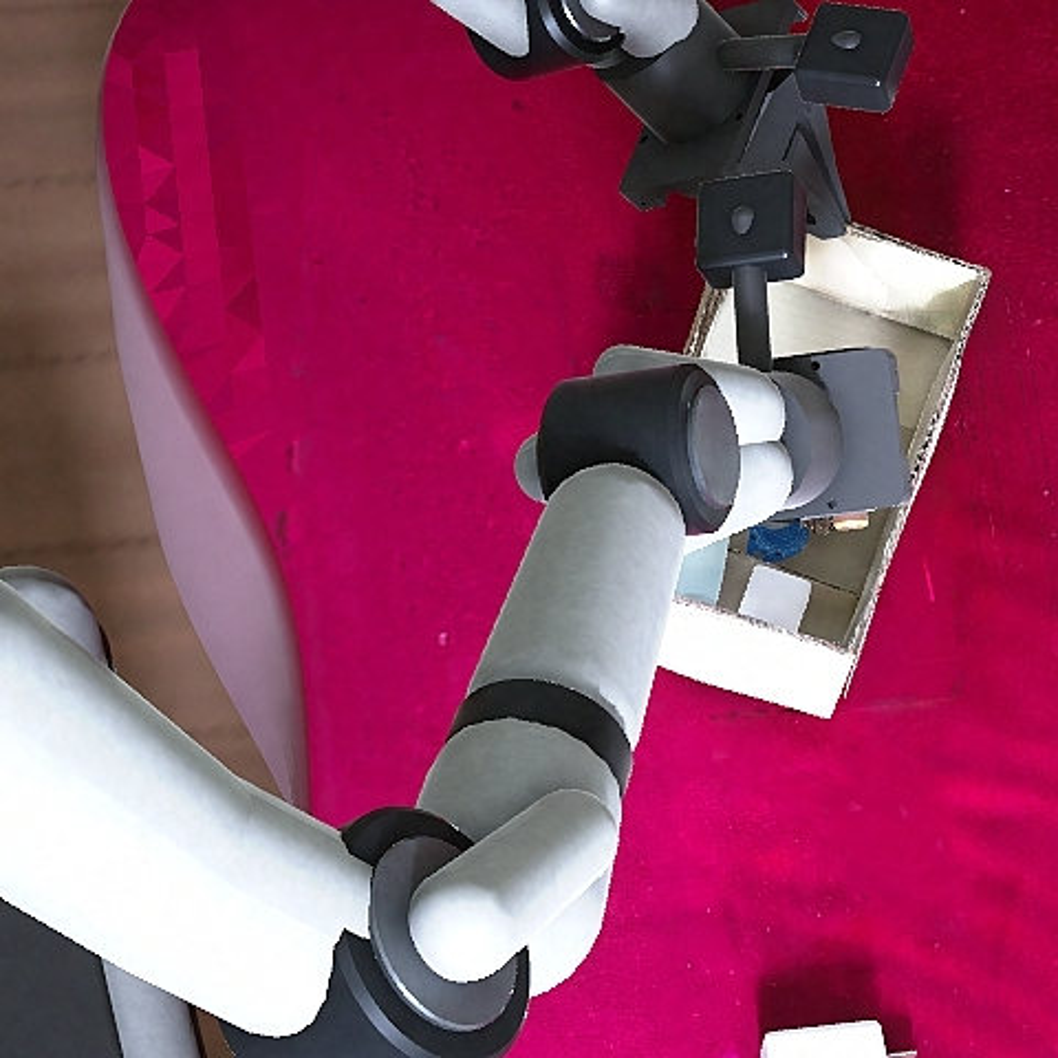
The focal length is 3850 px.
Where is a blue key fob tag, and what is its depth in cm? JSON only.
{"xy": [757, 541], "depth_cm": 175.2}
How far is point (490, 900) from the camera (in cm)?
118.5
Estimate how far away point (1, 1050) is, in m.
1.88
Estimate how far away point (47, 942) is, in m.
1.91
